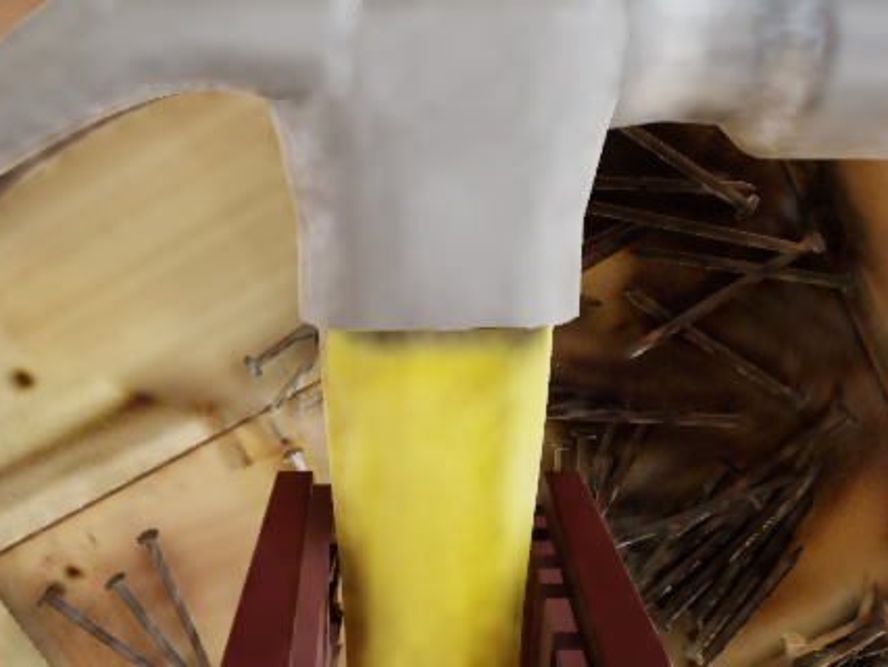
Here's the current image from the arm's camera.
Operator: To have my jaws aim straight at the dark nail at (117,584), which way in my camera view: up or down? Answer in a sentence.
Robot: Head down to aim at the dark nail at (117,584).
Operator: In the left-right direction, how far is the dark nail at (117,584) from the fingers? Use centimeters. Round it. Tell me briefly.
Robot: 7 centimetres left.
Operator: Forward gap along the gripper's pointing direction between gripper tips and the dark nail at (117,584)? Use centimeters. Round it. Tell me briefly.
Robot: Still 9 centimetres.
